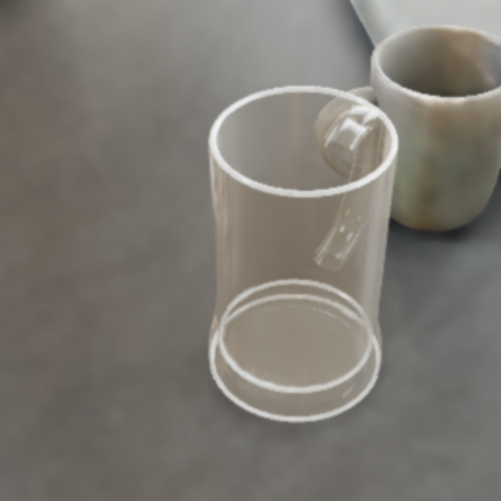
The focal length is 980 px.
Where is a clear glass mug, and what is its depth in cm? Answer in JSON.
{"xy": [282, 212], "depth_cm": 43.3}
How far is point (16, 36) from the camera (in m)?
0.846
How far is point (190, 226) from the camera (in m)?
0.650
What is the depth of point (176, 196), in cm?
67.4
